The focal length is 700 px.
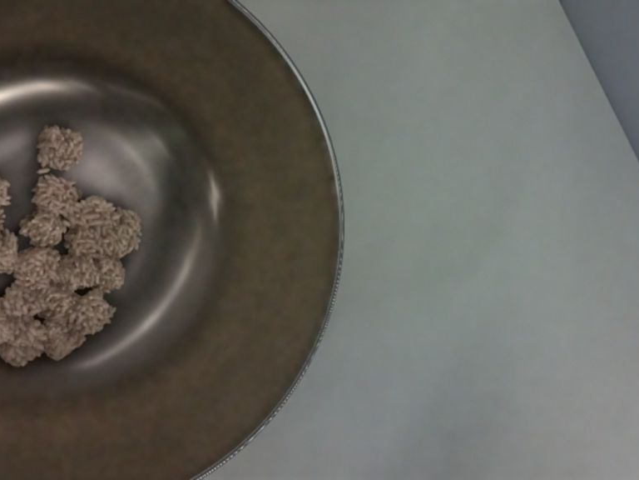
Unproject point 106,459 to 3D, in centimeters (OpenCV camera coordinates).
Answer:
(-9.2, 9.4, 30.1)

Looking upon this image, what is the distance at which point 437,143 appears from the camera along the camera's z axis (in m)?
0.470

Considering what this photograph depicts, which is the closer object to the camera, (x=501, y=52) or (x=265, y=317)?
(x=265, y=317)

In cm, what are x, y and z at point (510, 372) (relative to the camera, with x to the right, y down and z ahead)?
(14.1, 9.7, 51.7)

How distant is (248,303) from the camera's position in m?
0.353

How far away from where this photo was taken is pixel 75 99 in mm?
339

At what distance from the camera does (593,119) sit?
1.825 feet

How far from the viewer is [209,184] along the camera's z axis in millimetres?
367

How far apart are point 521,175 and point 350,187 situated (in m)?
0.153

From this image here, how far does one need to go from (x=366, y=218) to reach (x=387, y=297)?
5.3 centimetres

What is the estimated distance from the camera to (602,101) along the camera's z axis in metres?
0.561

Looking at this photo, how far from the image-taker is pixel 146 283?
364 mm

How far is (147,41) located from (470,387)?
320mm

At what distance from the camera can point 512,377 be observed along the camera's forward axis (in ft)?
1.703

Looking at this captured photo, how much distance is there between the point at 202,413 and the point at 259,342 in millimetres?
42

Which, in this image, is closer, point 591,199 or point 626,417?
point 591,199

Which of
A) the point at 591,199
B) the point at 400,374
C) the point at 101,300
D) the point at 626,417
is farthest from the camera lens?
the point at 626,417

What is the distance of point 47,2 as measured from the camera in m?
0.292

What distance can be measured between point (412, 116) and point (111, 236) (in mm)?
215

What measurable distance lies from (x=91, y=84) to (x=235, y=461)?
21.9 centimetres

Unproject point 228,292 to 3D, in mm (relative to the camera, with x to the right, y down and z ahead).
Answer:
(-47, 27, 362)

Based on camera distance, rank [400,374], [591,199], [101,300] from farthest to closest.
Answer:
[591,199] > [400,374] > [101,300]

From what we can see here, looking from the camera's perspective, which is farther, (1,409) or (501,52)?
(501,52)
